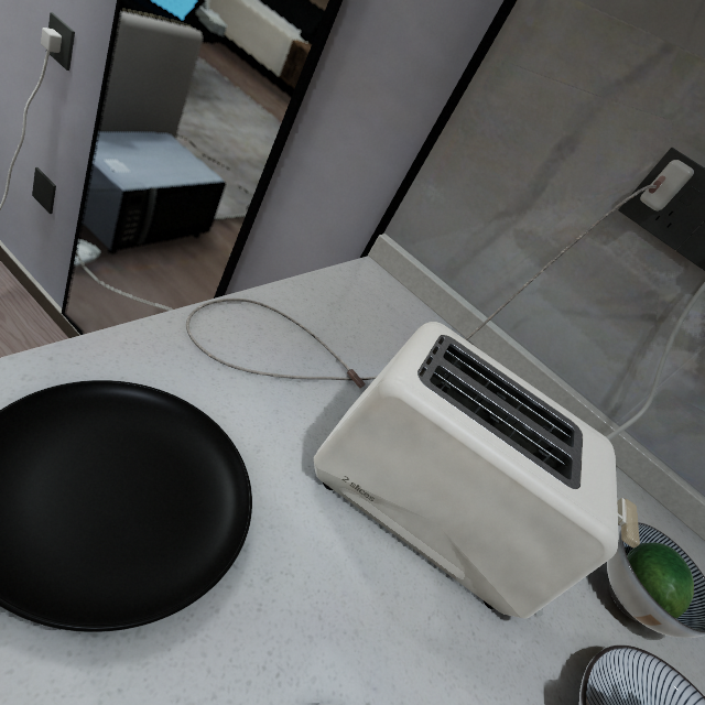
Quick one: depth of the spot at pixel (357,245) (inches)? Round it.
The spot at pixel (357,245) has a depth from the camera of 37 in.

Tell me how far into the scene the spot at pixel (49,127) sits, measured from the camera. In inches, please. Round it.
The spot at pixel (49,127) lies at roughly 53 in from the camera.

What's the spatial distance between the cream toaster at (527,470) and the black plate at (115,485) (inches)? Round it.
The direct distance between the cream toaster at (527,470) and the black plate at (115,485) works out to 12 in.

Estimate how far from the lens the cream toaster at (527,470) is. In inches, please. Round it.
The cream toaster at (527,470) appears at a camera distance of 15 in.

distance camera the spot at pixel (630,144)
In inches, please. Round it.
The depth of the spot at pixel (630,144) is 26 in.

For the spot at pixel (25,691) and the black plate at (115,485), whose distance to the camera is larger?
Between the spot at pixel (25,691) and the black plate at (115,485), the one lying at greater depth is the black plate at (115,485).

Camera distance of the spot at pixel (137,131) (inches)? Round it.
The distance between the lens and the spot at pixel (137,131) is 46 in.

